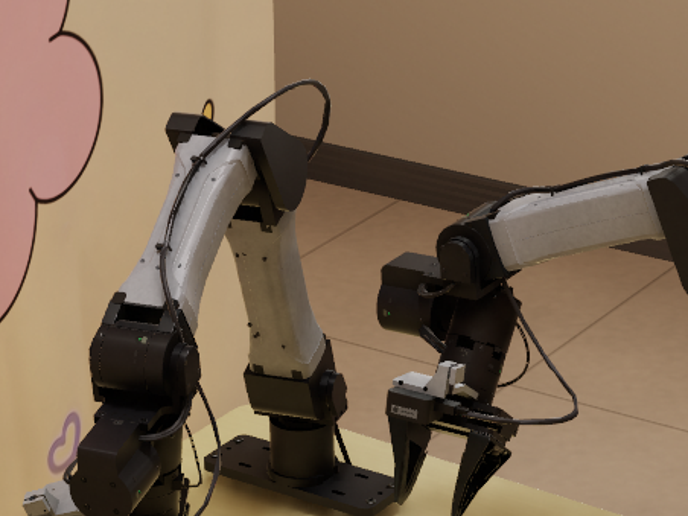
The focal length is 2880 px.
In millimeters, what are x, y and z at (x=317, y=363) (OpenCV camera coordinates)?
(-25, 99, 2697)

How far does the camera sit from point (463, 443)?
4539 millimetres

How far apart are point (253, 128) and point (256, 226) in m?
0.127

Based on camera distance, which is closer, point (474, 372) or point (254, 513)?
point (474, 372)

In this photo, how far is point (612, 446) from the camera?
14.823 ft

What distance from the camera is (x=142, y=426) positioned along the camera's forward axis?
2360 millimetres

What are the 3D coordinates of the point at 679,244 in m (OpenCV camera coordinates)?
(0.280, -0.011, 2.399)

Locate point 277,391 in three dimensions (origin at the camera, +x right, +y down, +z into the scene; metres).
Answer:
(-0.062, 0.126, 2.704)

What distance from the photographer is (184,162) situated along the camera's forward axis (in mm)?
2470

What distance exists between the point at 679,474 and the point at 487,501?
1692 mm

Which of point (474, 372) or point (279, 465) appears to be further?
point (279, 465)

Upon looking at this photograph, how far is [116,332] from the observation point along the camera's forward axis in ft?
7.793

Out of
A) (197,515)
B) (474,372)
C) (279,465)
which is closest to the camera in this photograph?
(197,515)

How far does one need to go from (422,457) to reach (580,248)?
257 millimetres

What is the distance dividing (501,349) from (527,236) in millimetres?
126

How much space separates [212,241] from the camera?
2.447m

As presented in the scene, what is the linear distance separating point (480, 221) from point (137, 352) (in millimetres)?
349

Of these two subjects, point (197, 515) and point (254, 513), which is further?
point (254, 513)

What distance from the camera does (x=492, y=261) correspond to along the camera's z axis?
2530 mm

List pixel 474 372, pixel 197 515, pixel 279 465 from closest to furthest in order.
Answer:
pixel 197 515 → pixel 474 372 → pixel 279 465

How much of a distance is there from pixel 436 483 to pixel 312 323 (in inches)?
9.35

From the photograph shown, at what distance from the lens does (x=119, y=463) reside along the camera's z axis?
2331 millimetres

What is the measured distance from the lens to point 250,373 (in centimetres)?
270.3
